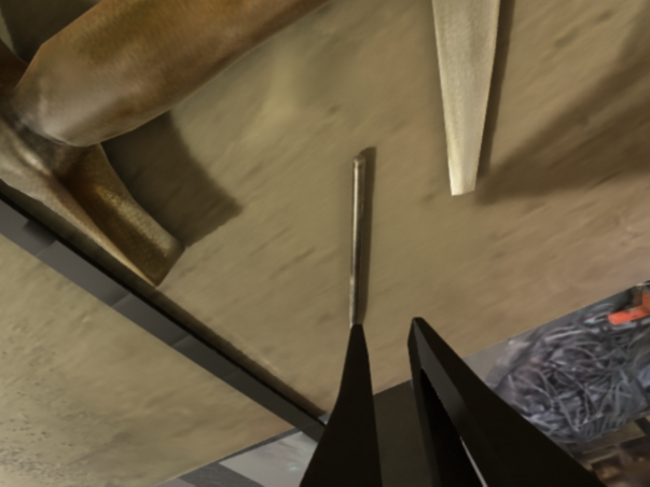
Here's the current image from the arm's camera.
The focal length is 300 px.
Input: Operator question: is the scissors at (470,13) to the gripper's left in this view?
[1] No
[2] Yes
Output: [1]
Input: Is the scissors at (470,13) still farther away than 1.9cm along the line the tool tip is pointing?
[1] Yes
[2] No
Output: [1]
Input: How much lateral travel brings the tool tip in line with the black strip at (79,267)?
[1] right 13.1cm
[2] left 13.1cm
Output: [2]
Input: The surface at (470,85) sits on which side of the fingers, left or right?
[1] right
[2] left
Output: [1]
Input: how much left or right till im lined up with the thin metal rod at (355,294)
(Unit: centimetres)
Output: left 0.7cm
